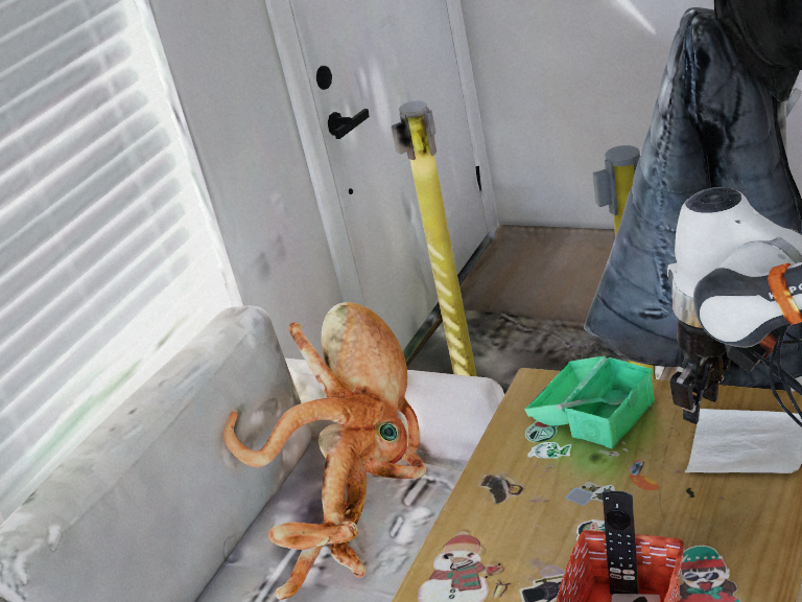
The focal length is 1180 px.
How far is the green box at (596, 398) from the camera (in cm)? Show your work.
True size ≈ 15.8 cm
Endpoints: (548, 384), (644, 412)
Apparent size = √((644 − 548)² + (412 − 384)²) = 100 px
Depth = focal length × true size ÷ apparent size = 1180 × 15.8 ÷ 100 = 186.4 cm
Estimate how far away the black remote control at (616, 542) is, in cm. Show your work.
True size ≈ 3.9 cm
Endpoints: (605, 543), (635, 541)
Apparent size = √((635 − 605)² + (543 − 541)²) = 30 px
Depth = focal length × true size ÷ apparent size = 1180 × 3.9 ÷ 30 = 153.4 cm
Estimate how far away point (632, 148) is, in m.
2.465
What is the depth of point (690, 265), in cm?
150.6
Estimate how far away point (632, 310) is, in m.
2.123
